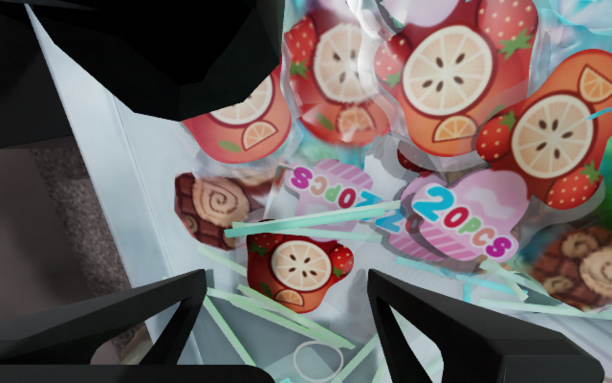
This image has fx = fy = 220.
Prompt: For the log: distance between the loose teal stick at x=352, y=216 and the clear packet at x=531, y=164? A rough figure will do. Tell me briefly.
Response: Roughly 7 centimeters in a straight line.

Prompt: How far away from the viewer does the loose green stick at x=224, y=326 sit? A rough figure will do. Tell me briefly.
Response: Estimated at 14 centimeters.

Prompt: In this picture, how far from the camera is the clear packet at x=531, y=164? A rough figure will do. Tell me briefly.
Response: Looks like 9 centimeters.

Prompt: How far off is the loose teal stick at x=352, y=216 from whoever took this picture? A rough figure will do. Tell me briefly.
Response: Estimated at 11 centimeters.

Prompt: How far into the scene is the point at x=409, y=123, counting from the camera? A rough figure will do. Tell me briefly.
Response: Somewhere near 9 centimeters.

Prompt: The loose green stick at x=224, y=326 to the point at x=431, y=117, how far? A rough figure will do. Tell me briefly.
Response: Around 16 centimeters.

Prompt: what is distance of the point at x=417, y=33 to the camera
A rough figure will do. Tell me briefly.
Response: 8 centimeters.

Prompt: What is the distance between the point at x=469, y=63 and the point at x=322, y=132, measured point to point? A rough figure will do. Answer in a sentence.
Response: They're about 6 centimeters apart.

